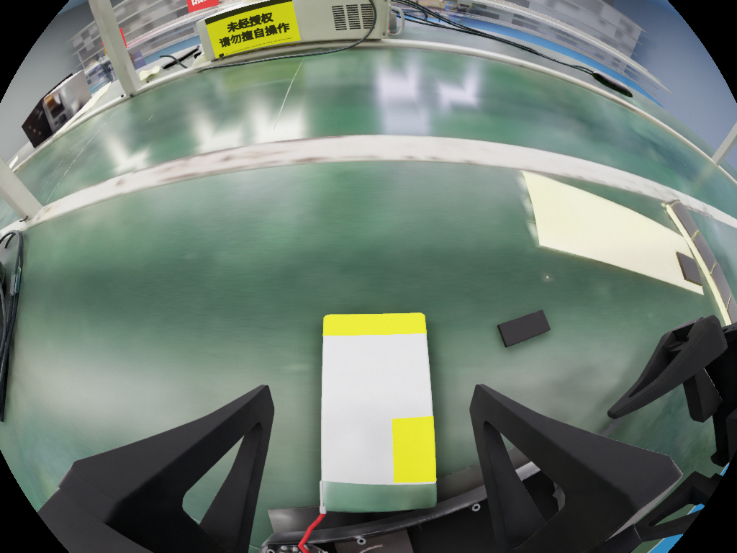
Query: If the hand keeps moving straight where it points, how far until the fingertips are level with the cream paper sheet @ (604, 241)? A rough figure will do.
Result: 5 inches
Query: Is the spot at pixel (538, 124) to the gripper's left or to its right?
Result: Right
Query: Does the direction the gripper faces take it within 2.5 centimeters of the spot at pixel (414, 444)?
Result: No
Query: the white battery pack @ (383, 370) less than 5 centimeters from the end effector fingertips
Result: Yes
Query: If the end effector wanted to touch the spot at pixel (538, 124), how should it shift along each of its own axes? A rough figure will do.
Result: Right 10 inches / up 7 inches / forward 12 inches
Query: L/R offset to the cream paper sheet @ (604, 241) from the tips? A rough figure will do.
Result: Right 9 inches
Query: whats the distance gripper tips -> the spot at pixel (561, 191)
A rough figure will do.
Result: 11 inches
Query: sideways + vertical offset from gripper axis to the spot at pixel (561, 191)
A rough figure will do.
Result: Right 8 inches / up 3 inches
